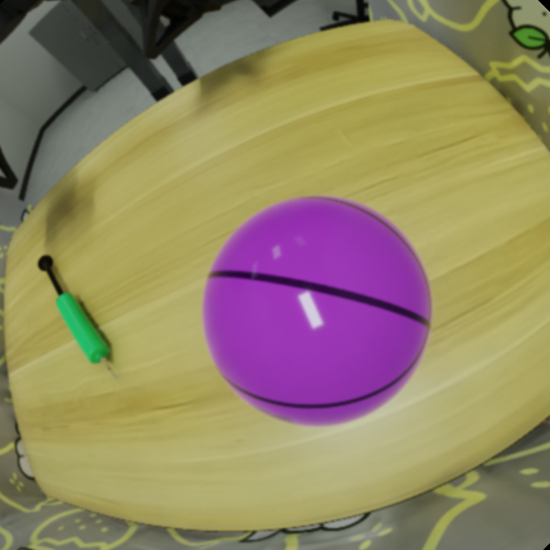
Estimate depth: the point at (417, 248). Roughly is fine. 8 inches.
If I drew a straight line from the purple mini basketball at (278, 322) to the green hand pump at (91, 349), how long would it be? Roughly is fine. 10 inches.
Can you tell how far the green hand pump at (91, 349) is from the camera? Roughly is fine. 9 inches.
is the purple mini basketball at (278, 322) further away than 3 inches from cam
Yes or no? Yes.
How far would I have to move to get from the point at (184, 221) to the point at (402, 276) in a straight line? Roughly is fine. 9 inches.
